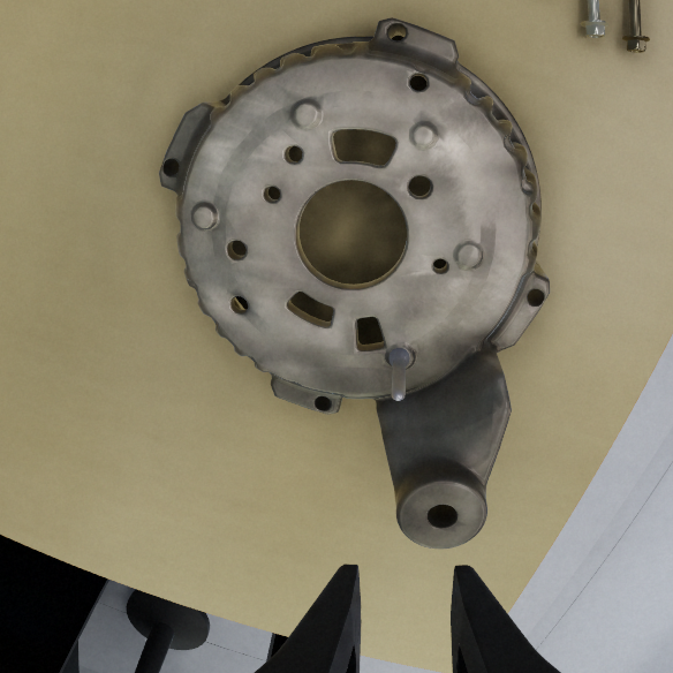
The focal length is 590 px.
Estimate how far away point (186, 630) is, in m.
1.29
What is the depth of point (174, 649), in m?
1.36
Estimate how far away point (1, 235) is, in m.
0.21
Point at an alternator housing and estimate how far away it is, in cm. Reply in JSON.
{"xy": [430, 372], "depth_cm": 20.1}
